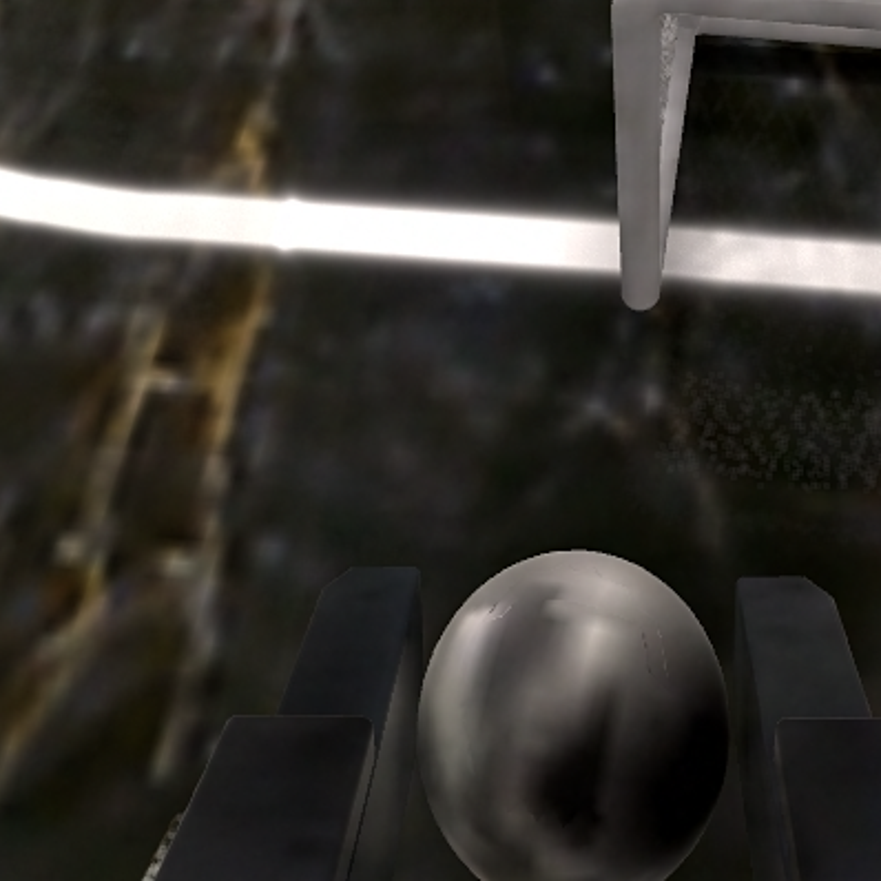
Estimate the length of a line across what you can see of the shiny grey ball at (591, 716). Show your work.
Physical size: about 2.8 cm
Edge pixels: (418, 716), (729, 716)
Size in the image = 729 - 418 = 311 px
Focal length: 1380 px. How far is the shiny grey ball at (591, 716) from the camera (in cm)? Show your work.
Depth = focal length * physical size / size in the image = 1380 * 2.8 / 311 = 12.4 cm
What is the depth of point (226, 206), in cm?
22.2
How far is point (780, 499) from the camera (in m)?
0.193
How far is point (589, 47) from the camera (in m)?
0.237
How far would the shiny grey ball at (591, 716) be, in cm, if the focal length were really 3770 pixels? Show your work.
Depth = focal length * physical size / size in the image = 3770 * 2.8 / 311 = 33.9 cm
